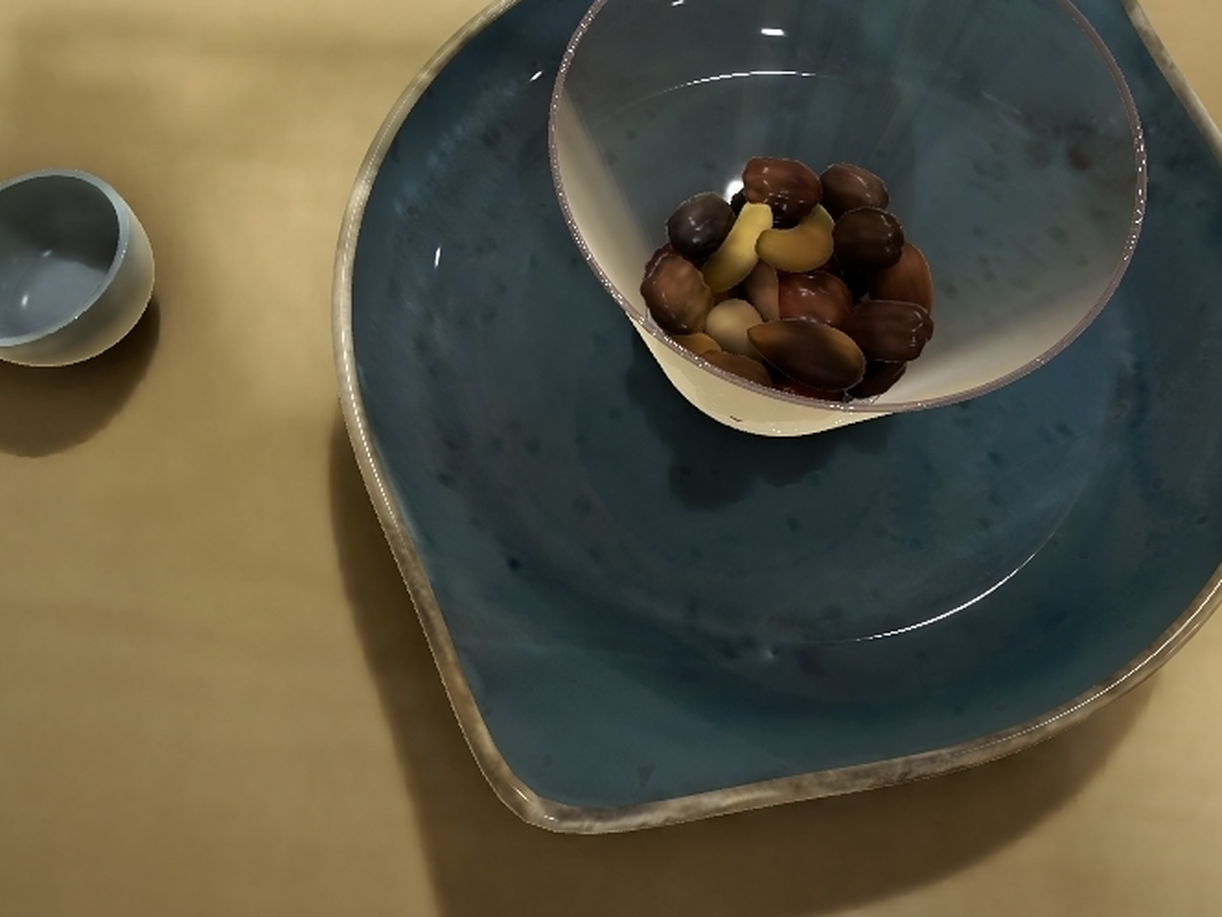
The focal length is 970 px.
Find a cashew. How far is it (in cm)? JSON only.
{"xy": [740, 249], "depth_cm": 19.1}
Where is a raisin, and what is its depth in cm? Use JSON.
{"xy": [714, 220], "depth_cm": 19.4}
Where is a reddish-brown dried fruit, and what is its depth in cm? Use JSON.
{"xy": [678, 280], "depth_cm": 18.9}
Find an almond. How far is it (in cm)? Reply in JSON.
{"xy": [814, 365], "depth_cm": 18.3}
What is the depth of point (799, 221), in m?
0.20
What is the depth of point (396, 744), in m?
0.19
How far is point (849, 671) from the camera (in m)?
0.18
